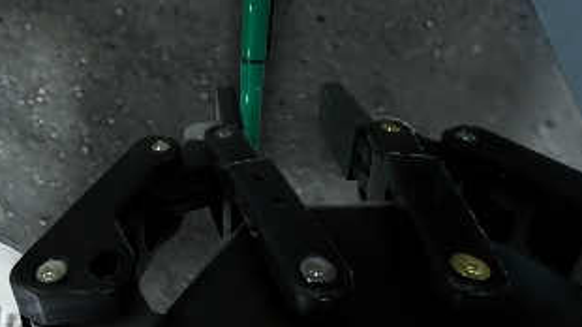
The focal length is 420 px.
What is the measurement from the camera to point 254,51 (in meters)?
0.19

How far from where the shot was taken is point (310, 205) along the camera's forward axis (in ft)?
0.34

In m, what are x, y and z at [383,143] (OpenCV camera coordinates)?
(0.022, -0.007, 0.124)

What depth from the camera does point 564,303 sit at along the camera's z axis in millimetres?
89

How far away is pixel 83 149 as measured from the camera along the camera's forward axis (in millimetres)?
208

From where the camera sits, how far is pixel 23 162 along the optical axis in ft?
0.67

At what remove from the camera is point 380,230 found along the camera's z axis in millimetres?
98

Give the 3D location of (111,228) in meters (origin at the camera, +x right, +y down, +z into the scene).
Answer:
(-0.038, 0.013, 0.084)

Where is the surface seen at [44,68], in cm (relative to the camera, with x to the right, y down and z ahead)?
(-12.2, -4.6, 18.0)

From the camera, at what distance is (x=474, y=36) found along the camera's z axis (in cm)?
22.6

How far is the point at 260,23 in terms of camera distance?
184 mm

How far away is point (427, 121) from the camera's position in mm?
247

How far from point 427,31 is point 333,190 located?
0.10 metres
